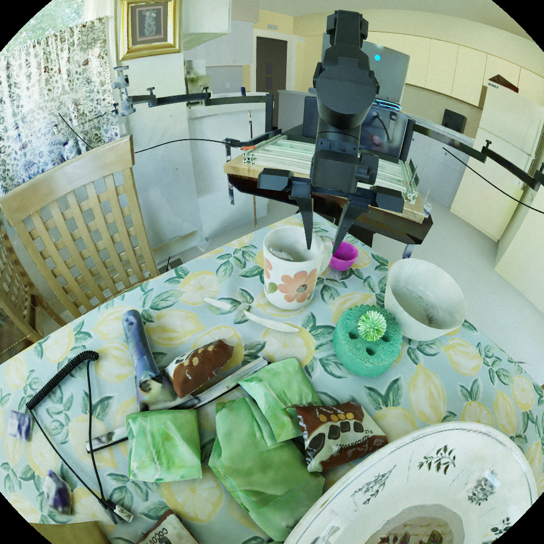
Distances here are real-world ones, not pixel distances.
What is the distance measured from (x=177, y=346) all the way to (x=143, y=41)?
1344mm

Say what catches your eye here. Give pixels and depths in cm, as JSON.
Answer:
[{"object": "green spiky ball", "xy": [372, 324], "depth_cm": 26.2}, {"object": "brown snack packet", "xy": [334, 437], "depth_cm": 20.7}, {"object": "green pack", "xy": [166, 449], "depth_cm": 18.3}, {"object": "small white bowl", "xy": [415, 292], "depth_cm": 37.6}, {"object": "chair", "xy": [75, 171], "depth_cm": 45.4}]

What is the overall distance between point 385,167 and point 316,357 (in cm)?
66.9

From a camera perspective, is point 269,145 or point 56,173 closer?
point 56,173

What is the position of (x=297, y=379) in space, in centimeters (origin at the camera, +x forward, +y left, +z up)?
(27.3, -3.1, -13.0)

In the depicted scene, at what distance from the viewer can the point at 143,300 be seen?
1.193ft

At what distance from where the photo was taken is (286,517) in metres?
0.143

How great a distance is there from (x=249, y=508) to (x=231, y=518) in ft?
0.112

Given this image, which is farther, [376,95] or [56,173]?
[376,95]

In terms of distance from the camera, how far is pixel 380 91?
2.274 ft

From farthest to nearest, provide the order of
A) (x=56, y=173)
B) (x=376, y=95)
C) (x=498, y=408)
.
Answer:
(x=376, y=95), (x=56, y=173), (x=498, y=408)

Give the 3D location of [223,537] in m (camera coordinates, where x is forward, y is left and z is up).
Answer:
(0.137, 0.050, -0.278)

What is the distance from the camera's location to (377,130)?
2.235 feet

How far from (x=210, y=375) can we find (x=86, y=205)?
59.1 centimetres

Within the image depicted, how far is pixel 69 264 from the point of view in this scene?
523mm

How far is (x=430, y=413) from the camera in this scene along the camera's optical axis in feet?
0.775

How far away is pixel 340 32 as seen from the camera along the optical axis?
22.6cm

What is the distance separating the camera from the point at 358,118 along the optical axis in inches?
7.65
